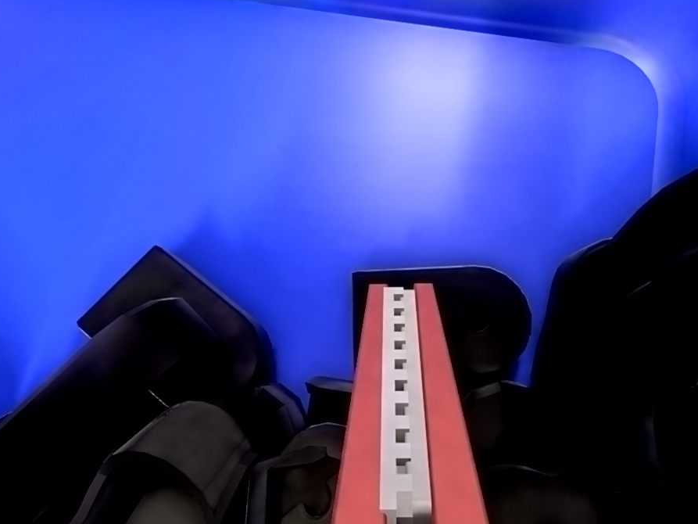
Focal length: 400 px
Query: Determine whether the point at 102,306 is within 6 inches of the end-effector fingertips. Return a boolean.
Result: True
Query: The point at 158,256: left or right of the hand?
Result: Left.
Query: Relative to where the hand is now, is the point at 574,222 left or right?
Result: Right.
